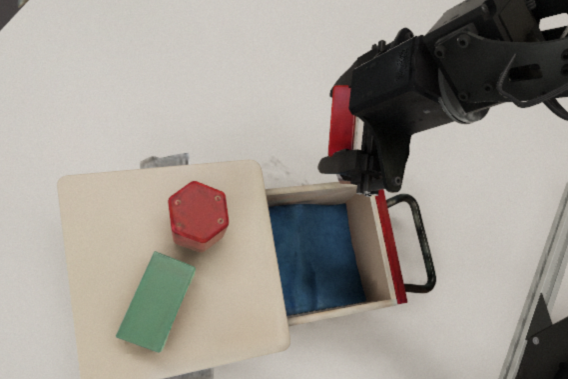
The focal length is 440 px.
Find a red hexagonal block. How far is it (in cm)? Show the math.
Pixel: (197, 199)
Edge pixels: (169, 219), (227, 213)
Size in the image = sqrt((227 - 169)^2 + (219 - 213)^2) = 58 px
Actual size ≈ 3.7 cm
Depth = focal length * actual size / size in the image = 440 * 3.7 / 58 = 28.1 cm
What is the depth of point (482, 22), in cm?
18.7
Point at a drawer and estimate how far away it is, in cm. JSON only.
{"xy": [379, 246], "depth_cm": 38.3}
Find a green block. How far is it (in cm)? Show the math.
Pixel: (152, 313)
Edge pixels: (138, 345), (174, 258)
Size in the image = sqrt((174 - 138)^2 + (345 - 258)^2) = 94 px
Actual size ≈ 5.9 cm
Depth = focal length * actual size / size in the image = 440 * 5.9 / 94 = 27.6 cm
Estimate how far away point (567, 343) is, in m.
0.481
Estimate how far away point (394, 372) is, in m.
0.455
